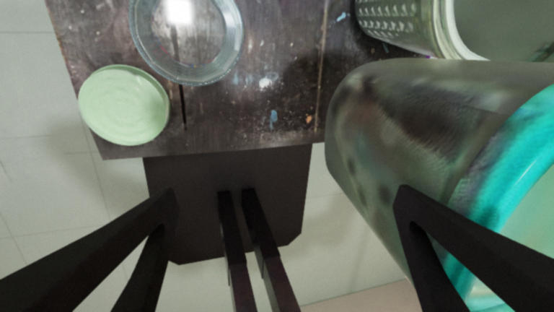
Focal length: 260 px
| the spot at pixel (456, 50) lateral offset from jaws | 14.9 centimeters to the right |
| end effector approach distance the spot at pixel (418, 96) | 3.1 centimeters |
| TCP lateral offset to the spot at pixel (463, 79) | 7.4 centimeters to the right |
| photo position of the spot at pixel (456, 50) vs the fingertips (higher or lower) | higher |
